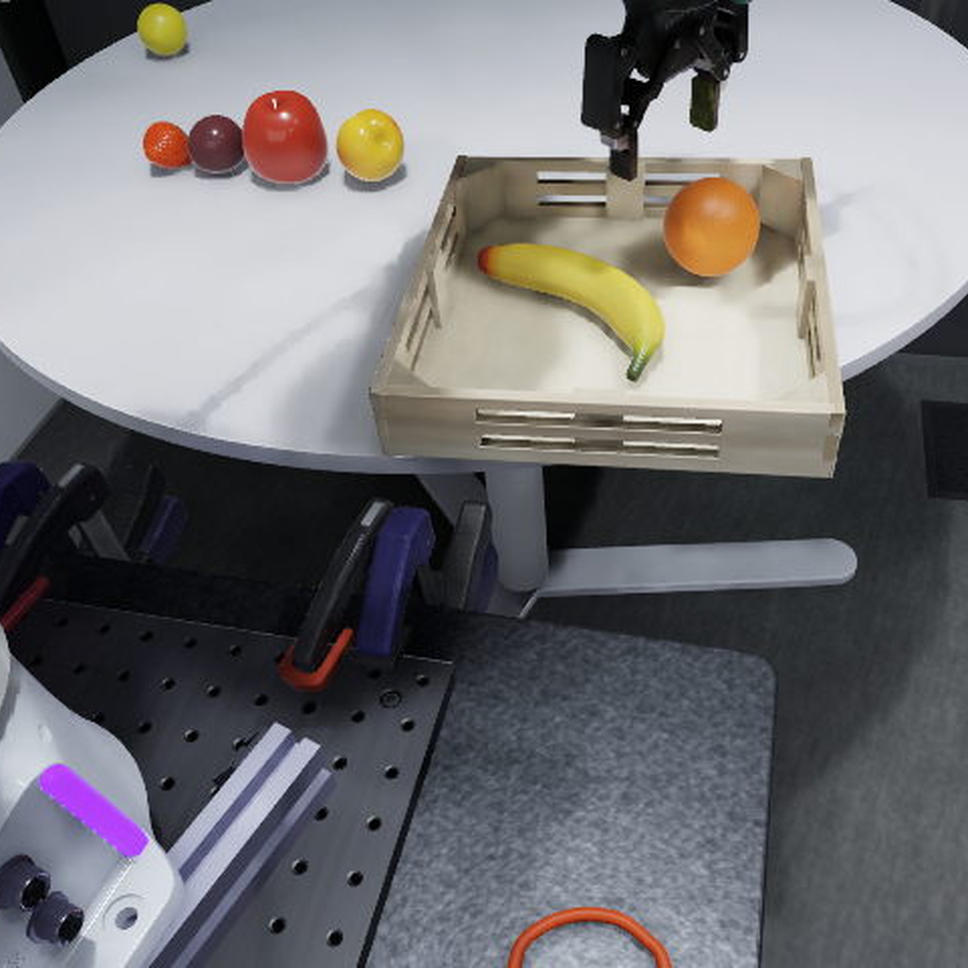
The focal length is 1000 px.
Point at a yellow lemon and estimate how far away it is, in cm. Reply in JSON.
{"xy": [170, 31], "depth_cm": 110.8}
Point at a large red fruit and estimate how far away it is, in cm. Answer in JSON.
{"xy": [287, 146], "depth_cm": 87.0}
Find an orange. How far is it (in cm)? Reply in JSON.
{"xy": [706, 234], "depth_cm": 70.9}
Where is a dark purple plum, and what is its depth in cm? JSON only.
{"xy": [216, 134], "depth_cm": 89.6}
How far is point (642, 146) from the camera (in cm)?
91.8
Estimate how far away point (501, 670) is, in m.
0.514
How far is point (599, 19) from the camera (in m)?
1.138
